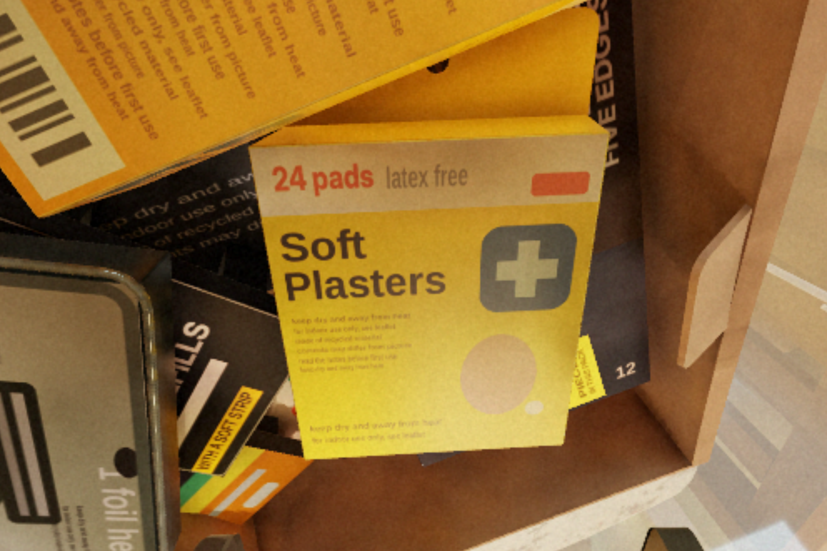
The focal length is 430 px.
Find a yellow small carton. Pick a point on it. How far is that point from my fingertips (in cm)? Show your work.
Where the fingertips would meet: pixel (441, 502), depth ~ 10.6 cm
Yellow small carton: pixel (399, 186), depth ~ 9.8 cm
Forward = object depth - fingertip depth = 9.8 - 10.6 = -0.8 cm
Right of the fingertips ~ -1.0 cm
Down from the fingertips ~ -7.5 cm
Straight-line distance = sqrt(forward**2 + right**2 + down**2) = sqrt((-0.8)**2 + (-1.0)**2 + (-7.5)**2) = 7.6 cm
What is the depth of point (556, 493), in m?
0.226
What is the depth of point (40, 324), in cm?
9.3
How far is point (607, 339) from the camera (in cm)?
18.7
